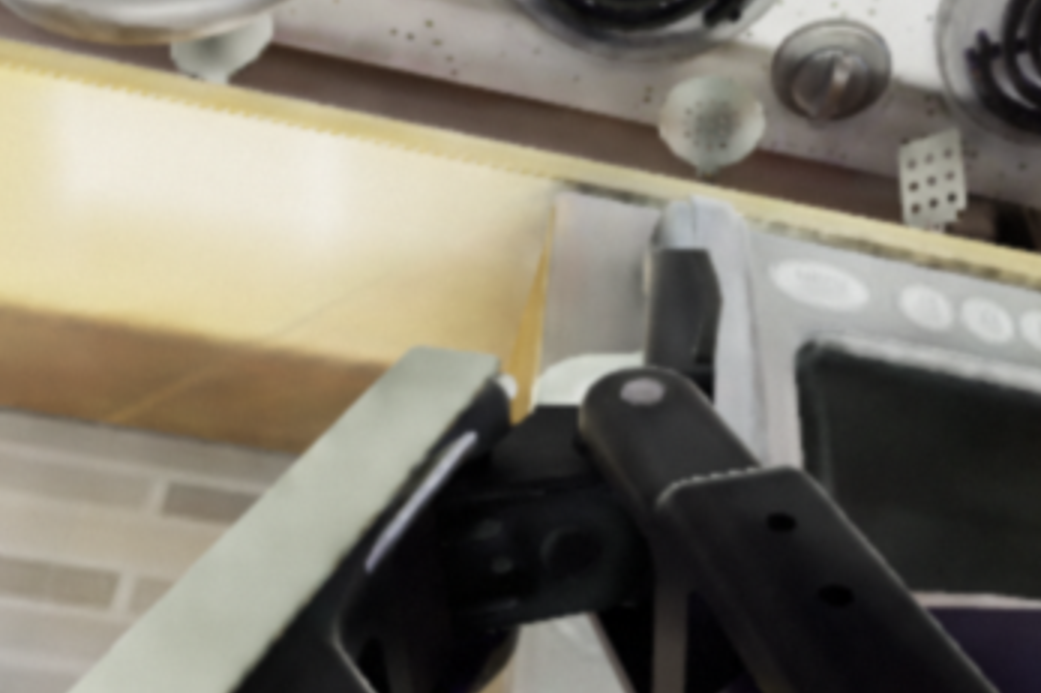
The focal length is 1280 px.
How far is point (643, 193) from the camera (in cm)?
32.2
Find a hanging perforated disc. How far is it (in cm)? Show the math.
Position in the image: (739, 148)
Edge pixels: (676, 87), (745, 155)
Span in pixels = sqrt((745 - 676)^2 + (155 - 87)^2) = 97 px
True span ≈ 4.1 cm
Distance from the camera = focal length * true span / span in pixels = 1280 * 4.1 / 97 = 54.1 cm
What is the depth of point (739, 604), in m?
0.089
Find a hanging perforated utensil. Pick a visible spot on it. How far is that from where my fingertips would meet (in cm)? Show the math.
Where the fingertips would meet: pixel (900, 302), depth ≈ 16.9 cm
Hanging perforated utensil: pixel (925, 223), depth ≈ 52.0 cm
Forward = object depth - fingertip depth = 52.0 - 16.9 = 35.1 cm
Right of the fingertips ≈ 8.8 cm
Down from the fingertips ≈ -4.5 cm
Straight-line distance = sqrt(forward^2 + right^2 + down^2) = sqrt(35.1^2 + 8.8^2 + (-4.5)^2) = 36.5 cm
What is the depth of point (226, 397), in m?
0.384
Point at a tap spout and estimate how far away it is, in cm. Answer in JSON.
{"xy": [64, 1], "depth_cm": 34.4}
